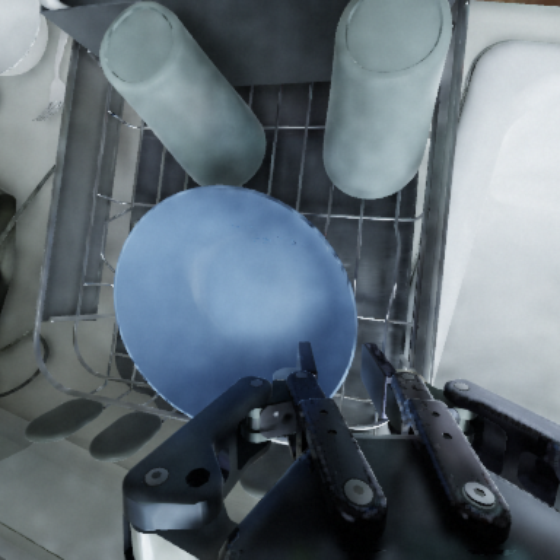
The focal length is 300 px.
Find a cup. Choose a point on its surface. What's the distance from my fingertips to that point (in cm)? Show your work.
Where the fingertips would meet: pixel (335, 358), depth ≈ 16.6 cm
Cup: pixel (393, 140), depth ≈ 19.1 cm
Ahead = object depth - fingertip depth = 19.1 - 16.6 = 2.5 cm
Right of the fingertips ≈ 4.2 cm
Down from the fingertips ≈ -13.2 cm
Straight-line distance = sqrt(ahead^2 + right^2 + down^2) = sqrt(2.5^2 + 4.2^2 + (-13.2)^2) = 14.1 cm
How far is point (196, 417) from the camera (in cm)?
9.3
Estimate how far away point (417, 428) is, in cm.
8.6
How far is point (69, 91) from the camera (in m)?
0.261
